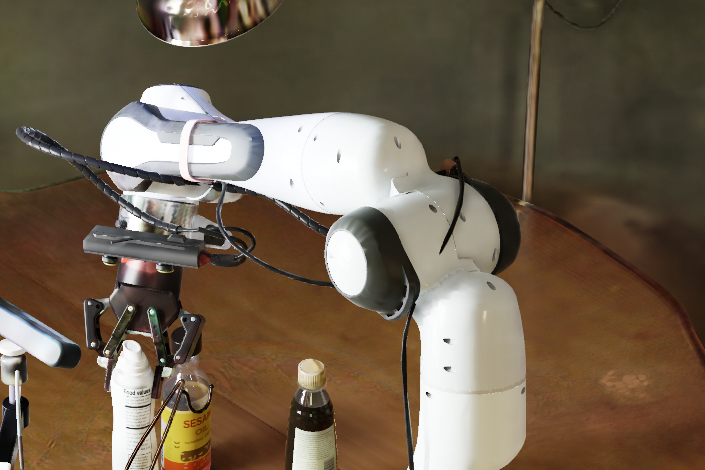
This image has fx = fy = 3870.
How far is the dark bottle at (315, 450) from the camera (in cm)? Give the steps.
Actual size ≈ 6.3 cm
Endpoints: (285, 450), (336, 450)
Apparent size = 336 - 285 = 51 px
Depth = focal length · actual size / apparent size = 3870 · 6.3 / 51 = 478.1 cm
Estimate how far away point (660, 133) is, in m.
5.35
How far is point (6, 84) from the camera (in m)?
5.37
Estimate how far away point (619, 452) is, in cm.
482.7
